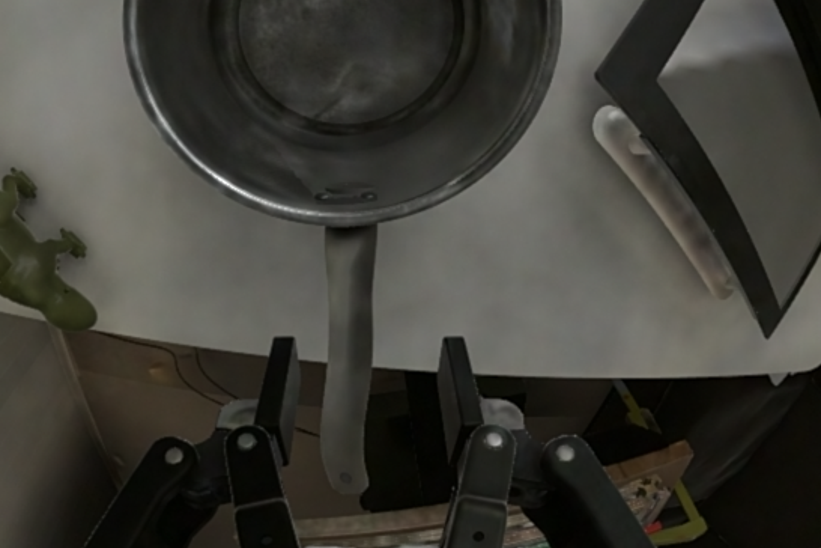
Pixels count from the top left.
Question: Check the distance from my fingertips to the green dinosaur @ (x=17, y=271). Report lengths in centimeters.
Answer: 22 cm.

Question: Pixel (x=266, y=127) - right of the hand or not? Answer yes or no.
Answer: No.

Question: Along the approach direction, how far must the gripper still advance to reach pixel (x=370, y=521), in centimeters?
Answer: 12 cm.

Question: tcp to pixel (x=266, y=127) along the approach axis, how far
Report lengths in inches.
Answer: 4 in.

